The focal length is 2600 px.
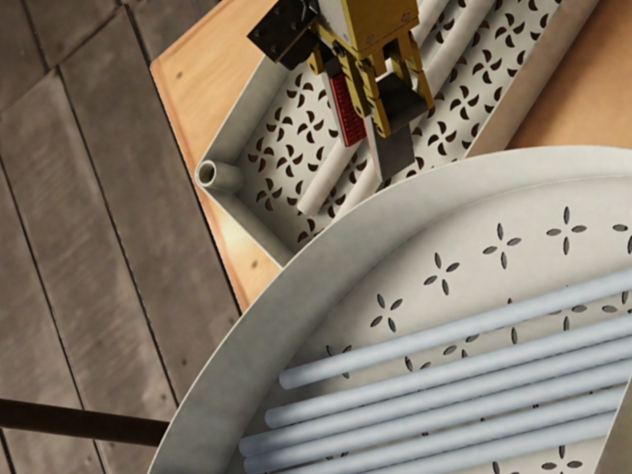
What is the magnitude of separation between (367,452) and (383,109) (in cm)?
21.0

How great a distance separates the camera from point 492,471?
4.023ft

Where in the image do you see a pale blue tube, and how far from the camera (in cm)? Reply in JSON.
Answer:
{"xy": [604, 351], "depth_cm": 118.3}

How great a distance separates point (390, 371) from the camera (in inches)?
50.33

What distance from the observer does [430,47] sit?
4.880 feet

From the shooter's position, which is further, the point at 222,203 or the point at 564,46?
the point at 222,203

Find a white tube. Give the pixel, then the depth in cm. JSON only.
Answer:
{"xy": [450, 49], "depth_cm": 146.3}

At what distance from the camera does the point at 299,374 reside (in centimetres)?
130.5

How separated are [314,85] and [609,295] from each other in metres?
0.39

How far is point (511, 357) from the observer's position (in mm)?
1219

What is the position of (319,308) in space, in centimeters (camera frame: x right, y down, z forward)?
(0.2, 3.6, 130.7)

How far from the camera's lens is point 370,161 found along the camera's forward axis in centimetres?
148.9

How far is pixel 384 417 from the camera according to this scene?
49.84 inches

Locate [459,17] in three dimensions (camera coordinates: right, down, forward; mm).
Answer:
(81, -123, 1462)

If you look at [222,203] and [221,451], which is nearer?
[221,451]

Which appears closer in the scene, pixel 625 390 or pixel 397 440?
pixel 625 390

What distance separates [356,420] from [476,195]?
126mm

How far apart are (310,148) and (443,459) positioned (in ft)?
1.13

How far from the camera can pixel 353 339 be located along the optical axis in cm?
129.8
